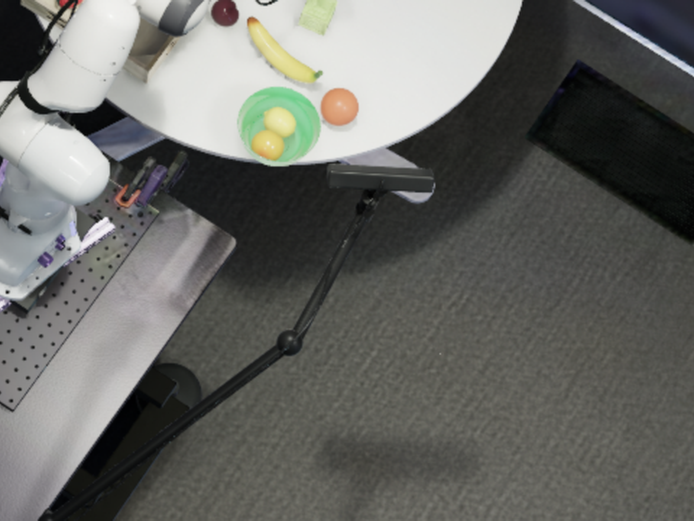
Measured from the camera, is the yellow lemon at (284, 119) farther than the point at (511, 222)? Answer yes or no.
No
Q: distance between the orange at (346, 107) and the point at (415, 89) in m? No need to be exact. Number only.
0.2
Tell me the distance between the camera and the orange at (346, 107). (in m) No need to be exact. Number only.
4.3
